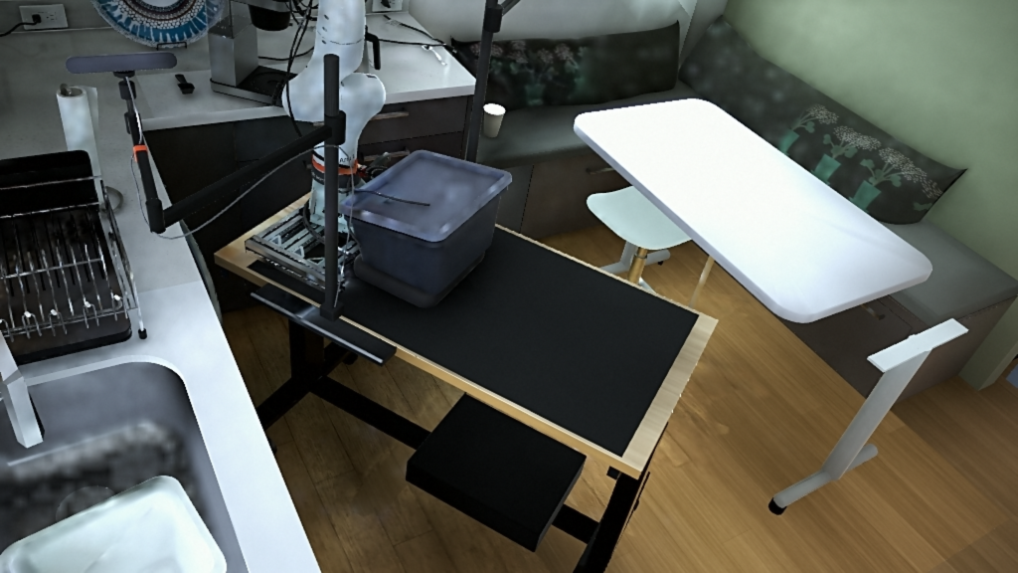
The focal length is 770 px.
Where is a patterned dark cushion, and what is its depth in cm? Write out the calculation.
Location: (580, 58)
Edge pixels: (578, 36), (586, 104)
Size in pixels = sqrt((586 - 578)^2 + (104 - 36)^2) = 68 px
Real size ≈ 31.4 cm
Depth = focal length * real size / size in pixels = 770 * 31.4 / 68 = 355.6 cm
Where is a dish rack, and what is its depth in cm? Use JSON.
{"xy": [39, 222], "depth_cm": 168.7}
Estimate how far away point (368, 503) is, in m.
2.42
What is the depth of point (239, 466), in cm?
138.9
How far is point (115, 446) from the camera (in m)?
1.63
